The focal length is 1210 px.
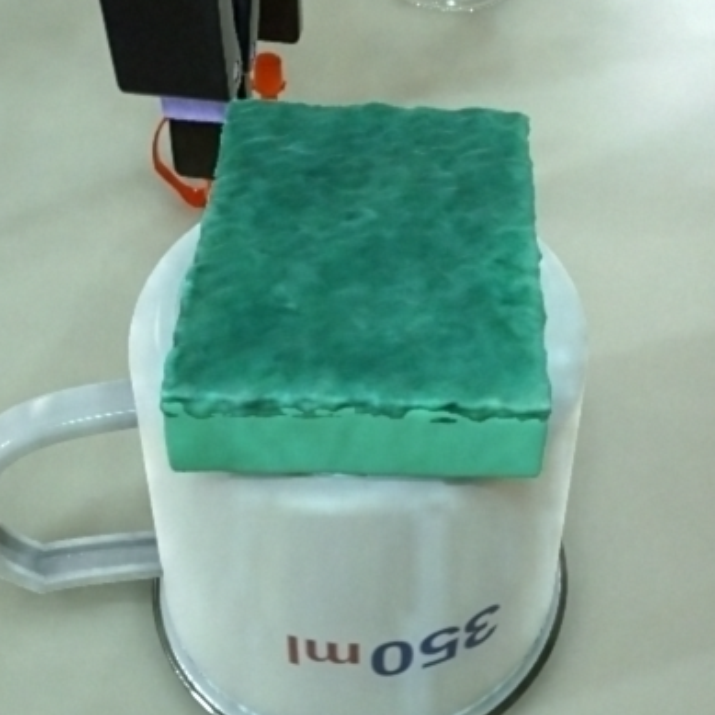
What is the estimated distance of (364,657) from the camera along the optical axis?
0.770ft

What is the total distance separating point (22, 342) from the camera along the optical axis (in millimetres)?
345

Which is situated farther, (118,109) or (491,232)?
(118,109)

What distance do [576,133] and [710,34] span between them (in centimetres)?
9.1

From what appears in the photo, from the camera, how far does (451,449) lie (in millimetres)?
193

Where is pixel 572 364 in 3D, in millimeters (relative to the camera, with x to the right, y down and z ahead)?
(39, 1, 219)

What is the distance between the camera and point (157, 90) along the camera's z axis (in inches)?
11.30

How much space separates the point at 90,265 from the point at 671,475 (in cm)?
17.9

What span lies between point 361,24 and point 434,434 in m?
0.305

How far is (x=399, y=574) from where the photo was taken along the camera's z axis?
21.7 cm

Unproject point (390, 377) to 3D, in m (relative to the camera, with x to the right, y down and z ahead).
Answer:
(0.005, 0.003, 0.189)

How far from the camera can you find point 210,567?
231mm

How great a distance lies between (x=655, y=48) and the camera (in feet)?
1.477

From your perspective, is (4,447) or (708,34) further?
(708,34)

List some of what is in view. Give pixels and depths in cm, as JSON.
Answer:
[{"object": "green sponge", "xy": [311, 300], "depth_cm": 20.1}]

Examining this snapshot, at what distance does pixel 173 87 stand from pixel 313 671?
0.137 metres

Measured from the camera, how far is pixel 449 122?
0.236 meters

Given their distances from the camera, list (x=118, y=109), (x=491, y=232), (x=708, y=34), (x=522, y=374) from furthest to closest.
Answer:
(x=708, y=34) → (x=118, y=109) → (x=491, y=232) → (x=522, y=374)
